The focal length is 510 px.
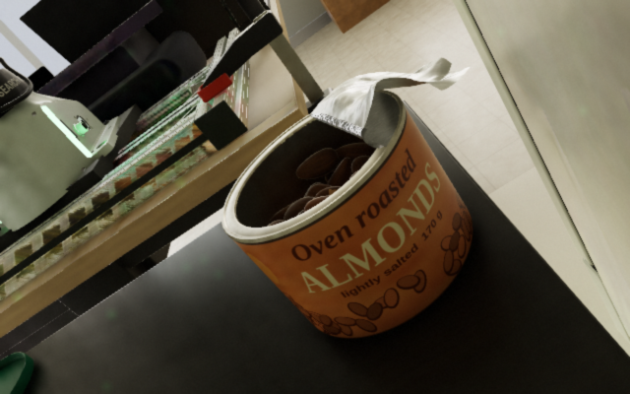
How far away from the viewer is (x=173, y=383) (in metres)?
0.252

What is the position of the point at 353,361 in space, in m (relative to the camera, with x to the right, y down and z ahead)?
(0.015, 0.062, 0.194)

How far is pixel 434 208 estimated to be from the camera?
0.607ft

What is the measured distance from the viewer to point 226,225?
201mm

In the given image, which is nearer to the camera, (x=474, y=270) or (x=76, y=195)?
(x=474, y=270)

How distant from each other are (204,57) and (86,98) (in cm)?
21.9

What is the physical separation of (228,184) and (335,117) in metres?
0.345

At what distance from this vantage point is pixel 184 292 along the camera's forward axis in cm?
31.8

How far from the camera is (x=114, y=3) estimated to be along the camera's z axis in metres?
0.934

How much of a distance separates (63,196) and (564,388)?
57.0cm

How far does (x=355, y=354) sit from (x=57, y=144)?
20.00 inches

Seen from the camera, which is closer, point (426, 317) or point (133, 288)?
point (426, 317)

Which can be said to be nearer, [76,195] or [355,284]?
[355,284]

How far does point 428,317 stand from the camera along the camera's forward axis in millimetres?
189

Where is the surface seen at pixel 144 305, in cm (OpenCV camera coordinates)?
(-11.2, 7.1, 33.7)

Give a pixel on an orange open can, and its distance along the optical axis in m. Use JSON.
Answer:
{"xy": [380, 214], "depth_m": 0.171}

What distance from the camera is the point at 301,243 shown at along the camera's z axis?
0.172 meters

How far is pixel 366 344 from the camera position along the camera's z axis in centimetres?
19.7
